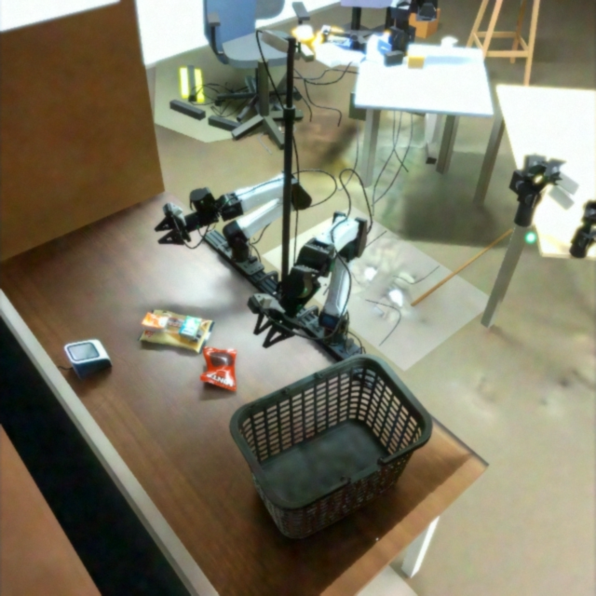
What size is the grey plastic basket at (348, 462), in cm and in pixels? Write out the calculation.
Physical size ≈ 44.2 cm
Opposite edges: (253, 480), (419, 402)
Size in the image = √((419 − 253)² + (480 − 402)²) = 183 px
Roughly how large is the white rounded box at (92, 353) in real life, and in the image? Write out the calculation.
Physical size ≈ 11.6 cm
Opposite edges: (71, 364), (104, 348)
Size in the image = √((104 − 71)² + (364 − 348)²) = 37 px
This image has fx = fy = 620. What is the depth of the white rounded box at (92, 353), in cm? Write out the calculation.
Depth = focal length × physical size ÷ size in the image = 620 × 11.6 ÷ 37 = 194.4 cm
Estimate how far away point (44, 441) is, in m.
1.318
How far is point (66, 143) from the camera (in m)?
2.156
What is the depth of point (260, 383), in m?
1.880
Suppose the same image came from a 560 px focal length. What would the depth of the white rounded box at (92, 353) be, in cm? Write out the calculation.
Depth = focal length × physical size ÷ size in the image = 560 × 11.6 ÷ 37 = 175.6 cm
